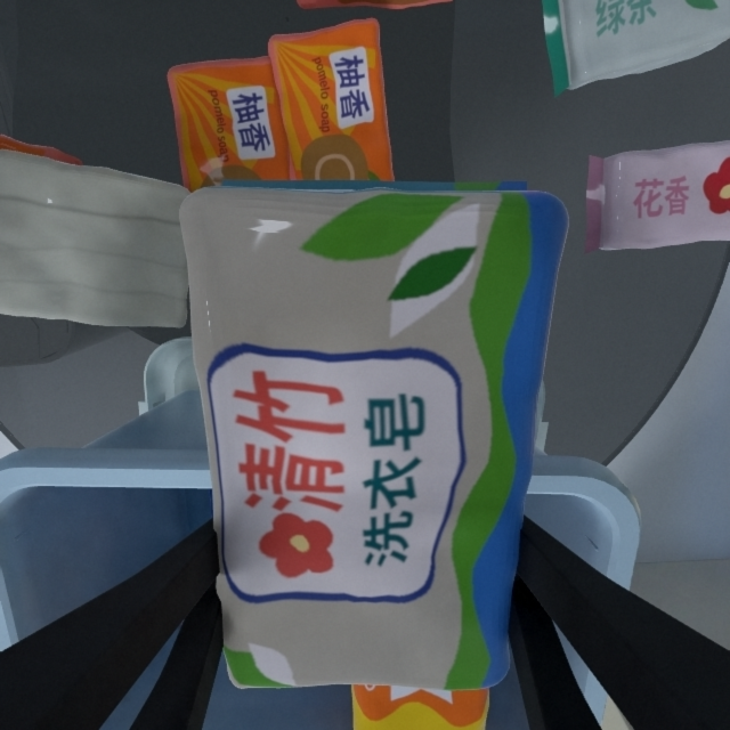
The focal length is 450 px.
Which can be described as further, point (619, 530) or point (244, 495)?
point (619, 530)

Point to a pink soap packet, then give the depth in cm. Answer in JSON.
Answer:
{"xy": [624, 210], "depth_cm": 29.2}

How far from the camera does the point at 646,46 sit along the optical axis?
26.7 cm

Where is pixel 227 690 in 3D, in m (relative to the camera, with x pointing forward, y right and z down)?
(0.266, -0.080, 0.191)

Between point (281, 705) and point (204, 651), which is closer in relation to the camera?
point (204, 651)

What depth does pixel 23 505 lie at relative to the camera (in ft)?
0.69

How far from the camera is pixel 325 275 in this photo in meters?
0.08

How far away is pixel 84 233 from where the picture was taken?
9.77 inches

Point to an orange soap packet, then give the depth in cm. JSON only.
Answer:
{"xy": [316, 113], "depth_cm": 27.1}

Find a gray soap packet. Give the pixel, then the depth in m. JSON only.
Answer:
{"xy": [326, 406], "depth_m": 0.083}

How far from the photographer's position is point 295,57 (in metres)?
0.26

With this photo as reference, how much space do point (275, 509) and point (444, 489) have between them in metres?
0.03

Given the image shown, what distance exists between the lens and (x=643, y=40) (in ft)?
0.87

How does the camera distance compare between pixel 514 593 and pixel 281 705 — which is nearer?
pixel 514 593

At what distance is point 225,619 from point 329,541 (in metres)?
0.03

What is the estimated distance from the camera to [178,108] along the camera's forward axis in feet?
0.89

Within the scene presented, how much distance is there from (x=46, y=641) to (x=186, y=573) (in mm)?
23

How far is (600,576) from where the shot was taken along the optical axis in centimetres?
7.4

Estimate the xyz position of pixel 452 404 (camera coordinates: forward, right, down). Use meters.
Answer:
(0.082, 0.016, 0.007)

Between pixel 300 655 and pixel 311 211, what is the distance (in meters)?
0.09
